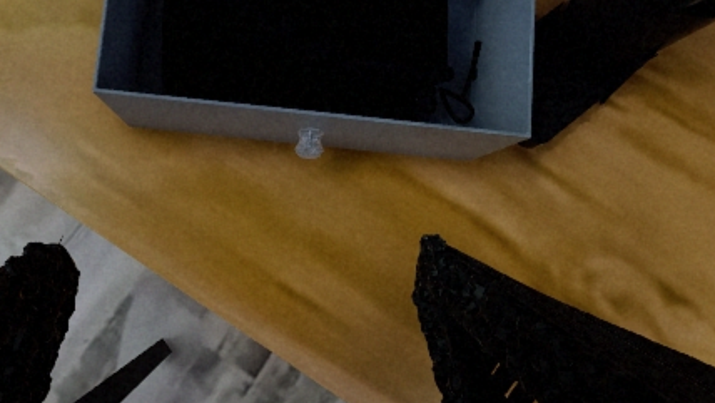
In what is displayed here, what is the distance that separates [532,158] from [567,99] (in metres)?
0.047

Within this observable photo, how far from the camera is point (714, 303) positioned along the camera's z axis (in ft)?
1.057

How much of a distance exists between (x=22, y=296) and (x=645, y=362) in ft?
0.352

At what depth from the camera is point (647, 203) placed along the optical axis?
32.4 centimetres

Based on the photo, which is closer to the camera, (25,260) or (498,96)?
(25,260)

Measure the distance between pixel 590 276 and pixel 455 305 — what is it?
247mm

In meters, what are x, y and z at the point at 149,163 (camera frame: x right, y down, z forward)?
(-0.143, -0.026, 0.223)

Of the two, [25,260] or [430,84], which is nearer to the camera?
[25,260]

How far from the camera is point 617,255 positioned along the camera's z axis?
309 millimetres

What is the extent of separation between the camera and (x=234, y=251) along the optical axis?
0.229m

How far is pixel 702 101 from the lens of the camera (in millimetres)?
355

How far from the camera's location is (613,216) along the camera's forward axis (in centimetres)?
31.4

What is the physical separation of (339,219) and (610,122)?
0.697 feet

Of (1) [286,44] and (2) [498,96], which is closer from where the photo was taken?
(1) [286,44]

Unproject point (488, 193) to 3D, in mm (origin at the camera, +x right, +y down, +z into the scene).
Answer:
(79, -5, 290)

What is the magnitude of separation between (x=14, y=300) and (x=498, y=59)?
0.278 m

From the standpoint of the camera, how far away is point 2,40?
0.677ft

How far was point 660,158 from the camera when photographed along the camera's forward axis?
13.16 inches

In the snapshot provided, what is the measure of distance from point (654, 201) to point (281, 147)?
10.41 inches

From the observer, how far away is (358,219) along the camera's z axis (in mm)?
258

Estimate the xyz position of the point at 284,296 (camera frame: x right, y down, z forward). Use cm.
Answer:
(-5.3, 6.2, 23.4)
